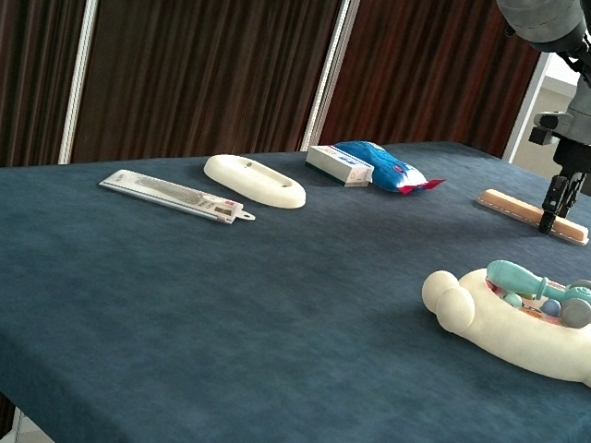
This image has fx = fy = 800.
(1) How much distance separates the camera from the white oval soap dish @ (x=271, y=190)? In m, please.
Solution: approximately 1.141 m
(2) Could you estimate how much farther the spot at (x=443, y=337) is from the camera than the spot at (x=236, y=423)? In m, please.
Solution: approximately 0.251 m
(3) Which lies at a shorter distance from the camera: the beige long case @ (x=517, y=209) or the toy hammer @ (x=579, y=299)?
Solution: the toy hammer
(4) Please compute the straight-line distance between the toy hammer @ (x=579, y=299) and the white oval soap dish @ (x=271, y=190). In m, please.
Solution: approximately 0.455 m
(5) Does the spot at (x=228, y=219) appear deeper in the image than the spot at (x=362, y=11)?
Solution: no
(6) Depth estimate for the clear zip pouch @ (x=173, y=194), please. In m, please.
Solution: approximately 1.056 m
